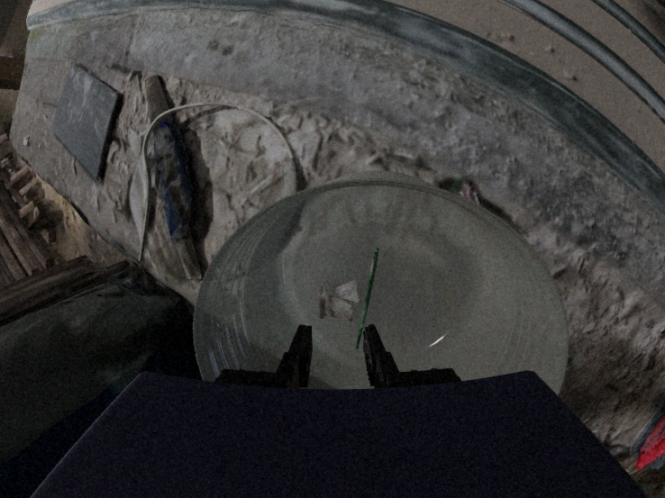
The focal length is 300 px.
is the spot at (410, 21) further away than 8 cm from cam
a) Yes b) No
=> a) Yes
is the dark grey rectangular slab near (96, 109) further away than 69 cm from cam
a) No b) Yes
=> a) No
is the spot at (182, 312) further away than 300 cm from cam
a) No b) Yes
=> a) No
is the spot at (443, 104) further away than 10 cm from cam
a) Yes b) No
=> a) Yes
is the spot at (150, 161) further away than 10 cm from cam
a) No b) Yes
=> b) Yes
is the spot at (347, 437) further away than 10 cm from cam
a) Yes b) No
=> b) No
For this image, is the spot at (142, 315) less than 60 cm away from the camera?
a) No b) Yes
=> a) No
